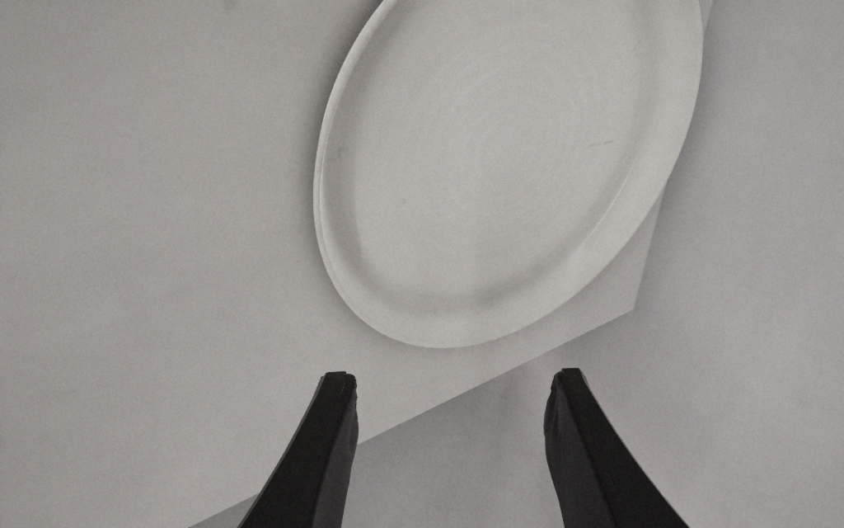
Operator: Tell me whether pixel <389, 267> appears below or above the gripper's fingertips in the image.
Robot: Above
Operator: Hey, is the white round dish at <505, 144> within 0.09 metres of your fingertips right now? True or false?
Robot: False
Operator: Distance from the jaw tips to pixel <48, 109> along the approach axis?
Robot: 0.069 metres
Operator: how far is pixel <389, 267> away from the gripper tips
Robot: 0.125 metres
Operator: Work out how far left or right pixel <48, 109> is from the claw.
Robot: 0.110 metres to the left
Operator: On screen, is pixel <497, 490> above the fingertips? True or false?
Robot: False
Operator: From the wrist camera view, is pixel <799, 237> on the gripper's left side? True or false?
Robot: False
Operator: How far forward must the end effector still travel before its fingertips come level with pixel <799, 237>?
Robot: 0.134 metres
